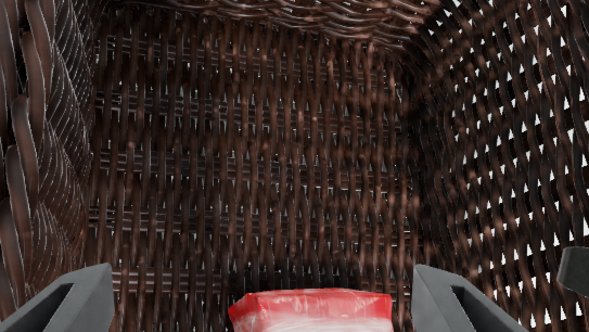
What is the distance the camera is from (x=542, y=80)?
0.25 meters

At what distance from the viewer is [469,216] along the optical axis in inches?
10.43

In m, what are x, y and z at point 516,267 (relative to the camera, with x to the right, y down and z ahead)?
(0.074, 0.034, 0.247)

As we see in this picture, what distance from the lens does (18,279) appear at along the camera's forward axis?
139 mm

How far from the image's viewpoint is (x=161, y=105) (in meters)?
0.27

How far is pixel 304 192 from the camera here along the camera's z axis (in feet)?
0.90

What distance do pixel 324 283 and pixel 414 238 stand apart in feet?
0.14

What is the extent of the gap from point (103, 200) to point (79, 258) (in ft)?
0.07

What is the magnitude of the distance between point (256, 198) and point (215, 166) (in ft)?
0.06

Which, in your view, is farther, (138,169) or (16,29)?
(138,169)

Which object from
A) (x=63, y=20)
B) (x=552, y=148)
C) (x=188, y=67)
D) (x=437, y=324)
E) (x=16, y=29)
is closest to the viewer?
(x=437, y=324)

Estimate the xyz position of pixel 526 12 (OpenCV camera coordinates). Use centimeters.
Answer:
(8.2, -5.4, 26.0)

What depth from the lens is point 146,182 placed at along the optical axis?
0.25 meters

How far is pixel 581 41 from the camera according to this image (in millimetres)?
241

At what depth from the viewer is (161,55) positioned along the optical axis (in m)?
0.27

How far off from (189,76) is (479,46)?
0.358 ft

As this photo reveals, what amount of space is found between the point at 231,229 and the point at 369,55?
100 mm

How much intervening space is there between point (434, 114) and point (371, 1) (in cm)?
5.1

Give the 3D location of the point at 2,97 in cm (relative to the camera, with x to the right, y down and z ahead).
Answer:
(-6.1, -1.4, 15.1)

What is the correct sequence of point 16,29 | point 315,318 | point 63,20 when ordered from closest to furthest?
point 16,29, point 63,20, point 315,318

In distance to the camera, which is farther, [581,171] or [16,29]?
[581,171]

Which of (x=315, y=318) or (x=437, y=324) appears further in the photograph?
(x=315, y=318)

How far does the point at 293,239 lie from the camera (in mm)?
262
